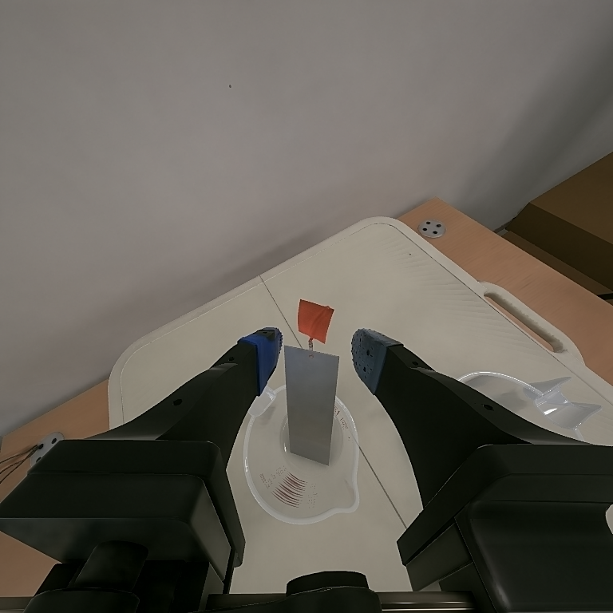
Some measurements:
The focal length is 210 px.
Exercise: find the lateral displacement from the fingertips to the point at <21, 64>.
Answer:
Left: 28.2 centimetres
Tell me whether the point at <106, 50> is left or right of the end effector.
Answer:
Left
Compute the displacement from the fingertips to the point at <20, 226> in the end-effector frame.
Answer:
Left: 39.4 centimetres, up: 2.7 centimetres and forward: 20.6 centimetres
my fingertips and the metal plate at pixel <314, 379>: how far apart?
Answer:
6.6 centimetres
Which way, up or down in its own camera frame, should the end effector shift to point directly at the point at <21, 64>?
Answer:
Up
